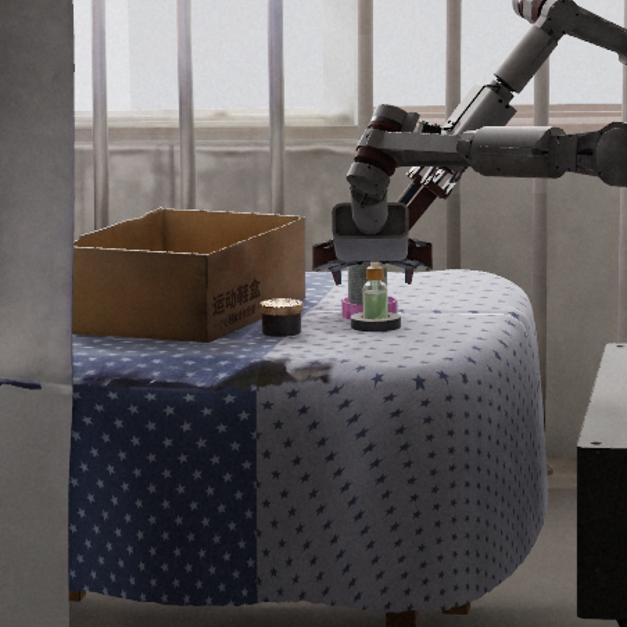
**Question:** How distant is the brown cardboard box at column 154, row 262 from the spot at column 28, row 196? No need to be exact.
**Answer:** About 19cm apart.

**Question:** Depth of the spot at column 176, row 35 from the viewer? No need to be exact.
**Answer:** 418cm.

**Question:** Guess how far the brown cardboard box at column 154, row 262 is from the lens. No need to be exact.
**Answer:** Around 317cm.

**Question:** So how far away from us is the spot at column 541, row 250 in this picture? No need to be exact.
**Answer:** 424cm.

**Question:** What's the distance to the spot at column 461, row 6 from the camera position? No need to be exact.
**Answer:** Close to 417cm.

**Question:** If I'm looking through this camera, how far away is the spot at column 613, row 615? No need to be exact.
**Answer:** That's 290cm.

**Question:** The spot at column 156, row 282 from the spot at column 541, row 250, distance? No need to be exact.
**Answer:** Roughly 120cm in a straight line.

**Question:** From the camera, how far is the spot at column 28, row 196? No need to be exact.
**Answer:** The camera is 306cm from the spot at column 28, row 196.

